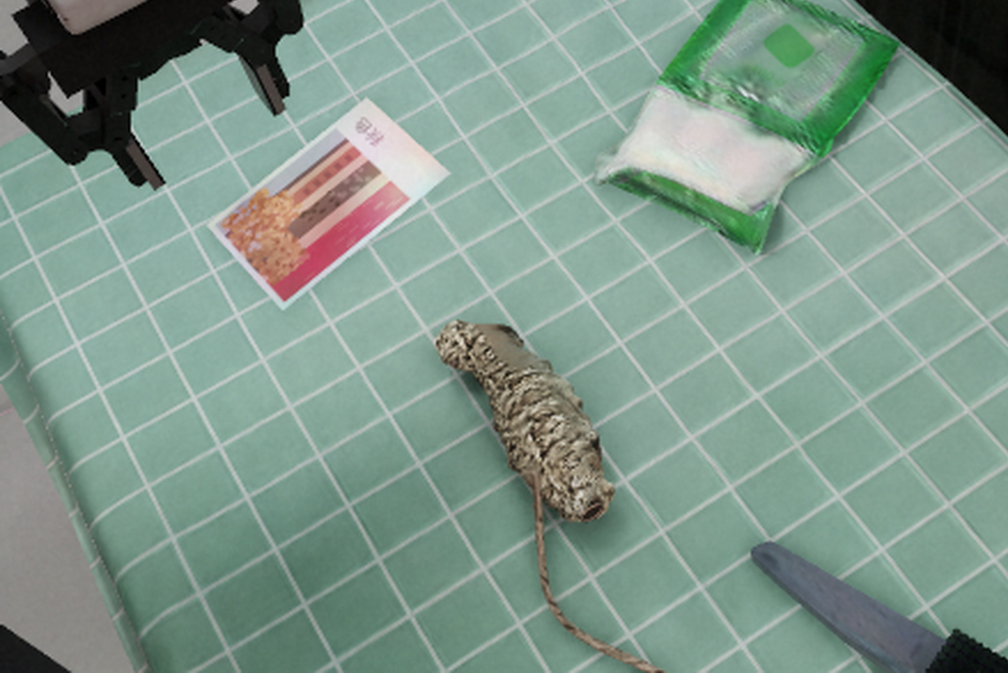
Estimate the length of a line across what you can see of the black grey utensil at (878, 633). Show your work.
Physical span ≈ 2.9 cm
Endpoints: (867, 658), (890, 608)
Apparent span = √((890 − 867)² + (658 − 608)²) = 55 px
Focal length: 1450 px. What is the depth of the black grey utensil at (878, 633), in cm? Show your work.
Depth = focal length × physical span ÷ apparent span = 1450 × 2.9 ÷ 55 = 76.5 cm
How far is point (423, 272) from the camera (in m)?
0.929
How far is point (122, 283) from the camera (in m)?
0.953
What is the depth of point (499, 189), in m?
0.957
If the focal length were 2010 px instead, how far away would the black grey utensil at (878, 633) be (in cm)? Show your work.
Depth = focal length × physical span ÷ apparent span = 2010 × 2.9 ÷ 55 = 106.0 cm
